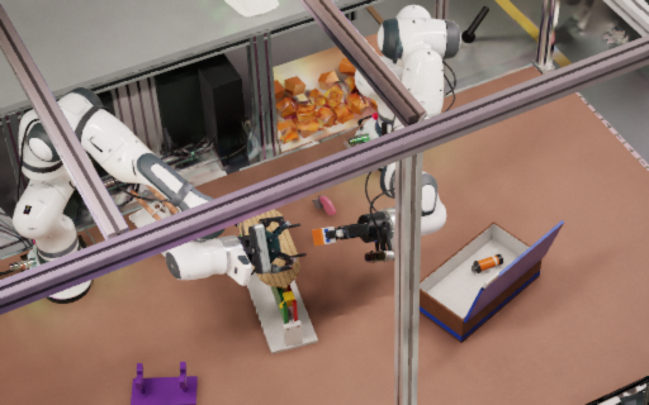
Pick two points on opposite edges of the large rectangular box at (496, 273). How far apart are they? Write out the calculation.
Physical size ≈ 19.9 cm
Edge pixels: (469, 241), (516, 296)
Apparent size = √((516 - 469)² + (296 - 241)²) = 72 px
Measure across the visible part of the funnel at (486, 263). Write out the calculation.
Physical size ≈ 9.2 cm
Edge pixels: (471, 268), (502, 259)
Apparent size = √((502 - 471)² + (268 - 259)²) = 32 px
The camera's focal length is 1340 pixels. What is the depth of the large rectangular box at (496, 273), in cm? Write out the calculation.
Distance from the camera = focal length × physical size / apparent size = 1340 × 19.9 / 72 = 370.4 cm
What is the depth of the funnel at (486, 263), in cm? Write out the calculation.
Distance from the camera = focal length × physical size / apparent size = 1340 × 9.2 / 32 = 385.2 cm
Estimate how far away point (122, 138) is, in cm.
317.8
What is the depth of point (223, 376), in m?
3.548
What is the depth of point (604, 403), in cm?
347.0
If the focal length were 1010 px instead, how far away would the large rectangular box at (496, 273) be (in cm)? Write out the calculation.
Distance from the camera = focal length × physical size / apparent size = 1010 × 19.9 / 72 = 279.2 cm
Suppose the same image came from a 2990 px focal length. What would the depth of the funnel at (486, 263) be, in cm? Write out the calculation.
Distance from the camera = focal length × physical size / apparent size = 2990 × 9.2 / 32 = 859.6 cm
